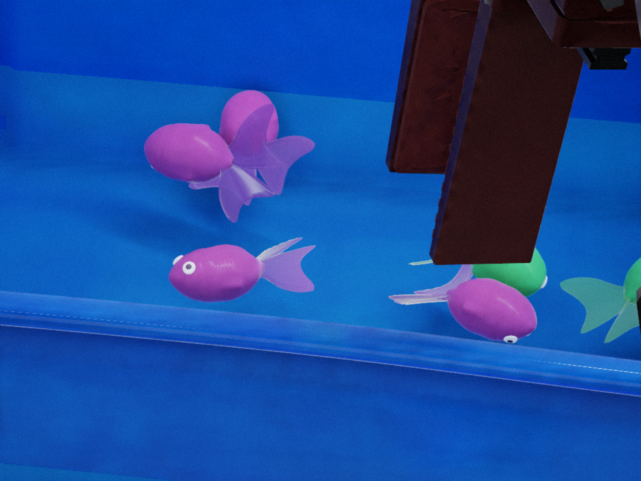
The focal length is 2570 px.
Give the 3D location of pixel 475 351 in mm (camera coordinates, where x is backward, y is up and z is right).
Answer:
(-570, -24, 34)

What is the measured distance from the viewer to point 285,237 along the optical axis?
2.446 ft

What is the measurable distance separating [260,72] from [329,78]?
2.1 centimetres

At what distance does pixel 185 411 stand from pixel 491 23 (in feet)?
0.465

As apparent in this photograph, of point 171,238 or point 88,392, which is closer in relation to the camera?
point 88,392

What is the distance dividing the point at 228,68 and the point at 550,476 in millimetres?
204

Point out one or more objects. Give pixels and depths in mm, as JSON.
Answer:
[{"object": "pink toy fish", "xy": [227, 277], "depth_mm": 680}, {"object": "green toy fish", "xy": [599, 305], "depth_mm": 682}]

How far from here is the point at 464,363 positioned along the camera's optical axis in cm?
56.9

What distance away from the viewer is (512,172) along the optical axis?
21.12 inches

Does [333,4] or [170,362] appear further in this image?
[333,4]

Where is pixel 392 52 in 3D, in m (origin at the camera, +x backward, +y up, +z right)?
(-0.739, 0.054, 0.021)

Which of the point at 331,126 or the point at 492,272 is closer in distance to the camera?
the point at 492,272

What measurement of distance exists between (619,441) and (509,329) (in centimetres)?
8.4

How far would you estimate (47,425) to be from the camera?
614 millimetres

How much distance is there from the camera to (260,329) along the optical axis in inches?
22.68

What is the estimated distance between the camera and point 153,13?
0.746 metres

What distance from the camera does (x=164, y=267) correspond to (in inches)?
28.93

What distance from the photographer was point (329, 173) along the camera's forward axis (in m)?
0.764
